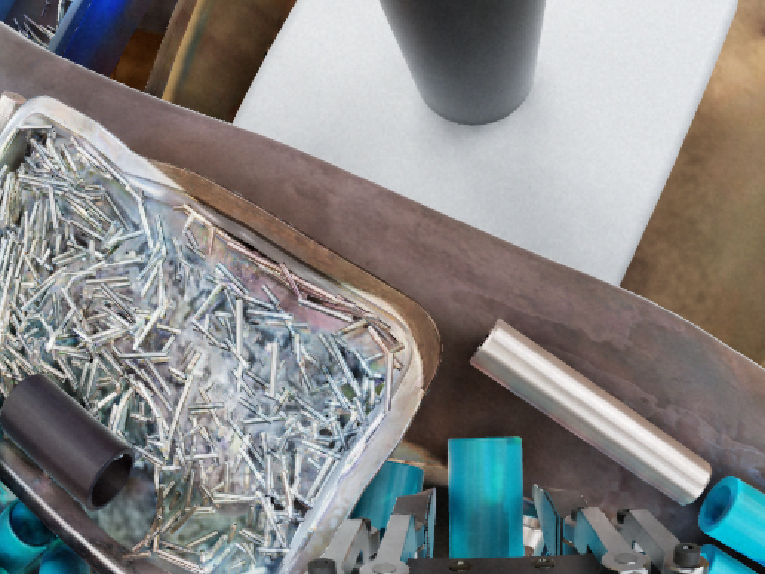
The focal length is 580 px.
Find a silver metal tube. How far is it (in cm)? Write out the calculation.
Location: (639, 438)
Edge pixels: (578, 437), (608, 393)
Size in the image = √((608 − 578)² + (437 − 393)²) = 53 px
Physical size ≈ 2.1 cm
Depth = focal length × physical size ÷ size in the image = 580 × 2.1 ÷ 53 = 23.0 cm
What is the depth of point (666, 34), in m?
0.56
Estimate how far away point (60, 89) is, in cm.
25.6
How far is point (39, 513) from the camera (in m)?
0.22
